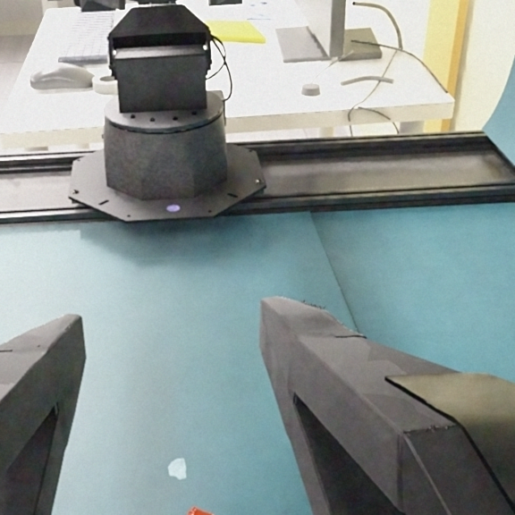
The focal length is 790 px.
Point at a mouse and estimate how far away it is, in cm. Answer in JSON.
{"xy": [63, 78], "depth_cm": 123.2}
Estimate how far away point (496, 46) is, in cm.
156.3
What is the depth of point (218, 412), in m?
0.578
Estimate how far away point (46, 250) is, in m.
0.786
